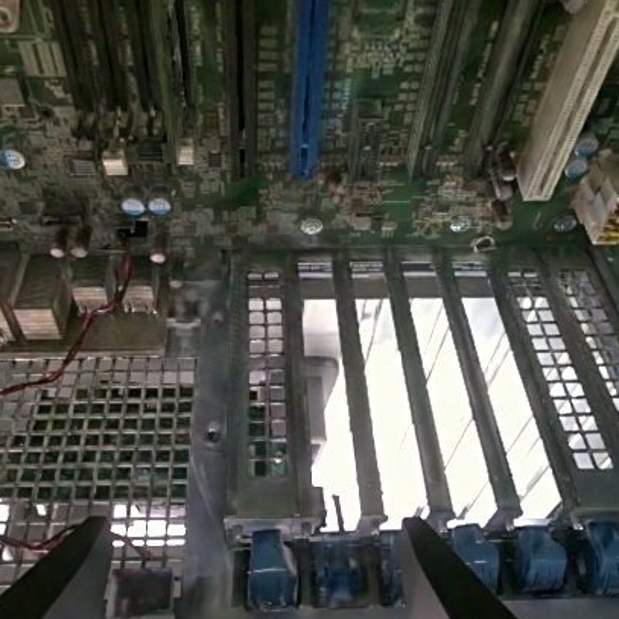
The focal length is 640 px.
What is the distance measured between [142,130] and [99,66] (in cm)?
2.1

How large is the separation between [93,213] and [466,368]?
0.477ft

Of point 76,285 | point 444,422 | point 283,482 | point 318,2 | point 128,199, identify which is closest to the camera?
point 318,2

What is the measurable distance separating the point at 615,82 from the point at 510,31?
4.4cm

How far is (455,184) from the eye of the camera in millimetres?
234

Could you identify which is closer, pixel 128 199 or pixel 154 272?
pixel 128 199

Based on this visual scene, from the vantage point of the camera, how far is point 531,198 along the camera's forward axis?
0.22 meters

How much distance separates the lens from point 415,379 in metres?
0.22

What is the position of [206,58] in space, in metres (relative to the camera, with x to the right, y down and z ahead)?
(-0.031, -0.075, 0.188)

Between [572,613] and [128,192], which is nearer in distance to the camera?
[572,613]

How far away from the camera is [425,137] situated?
0.671ft

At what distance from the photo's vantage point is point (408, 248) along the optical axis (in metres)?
0.26

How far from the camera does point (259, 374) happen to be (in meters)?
0.35

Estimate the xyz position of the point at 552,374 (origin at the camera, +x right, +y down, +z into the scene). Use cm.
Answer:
(15.2, 4.1, 41.0)

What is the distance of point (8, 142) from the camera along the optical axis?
201mm

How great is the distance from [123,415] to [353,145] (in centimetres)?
12.3

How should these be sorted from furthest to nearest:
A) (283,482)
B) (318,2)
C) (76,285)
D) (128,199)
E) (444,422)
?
(444,422) → (76,285) → (128,199) → (283,482) → (318,2)

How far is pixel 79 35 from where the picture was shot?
0.18 metres

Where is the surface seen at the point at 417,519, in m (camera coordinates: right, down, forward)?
(0.021, 0.041, 0.130)

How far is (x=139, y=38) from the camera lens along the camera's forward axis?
17.8 cm

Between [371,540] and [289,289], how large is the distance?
9.3 centimetres

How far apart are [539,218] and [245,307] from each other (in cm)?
11.9

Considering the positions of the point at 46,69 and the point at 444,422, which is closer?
the point at 46,69
